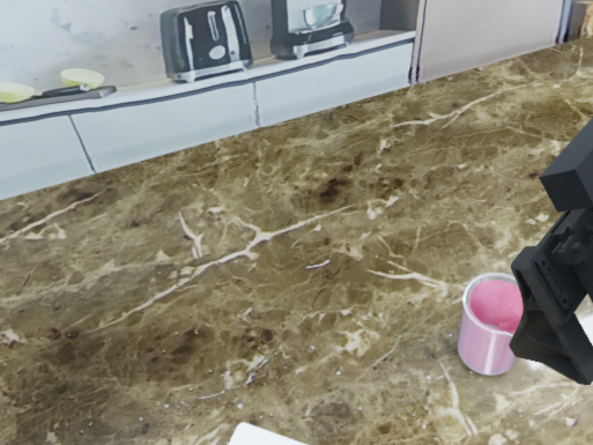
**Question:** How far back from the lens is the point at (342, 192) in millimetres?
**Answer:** 750mm

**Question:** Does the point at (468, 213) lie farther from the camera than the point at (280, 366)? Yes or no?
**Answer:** Yes

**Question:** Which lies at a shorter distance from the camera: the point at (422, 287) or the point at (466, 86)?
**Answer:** The point at (422, 287)

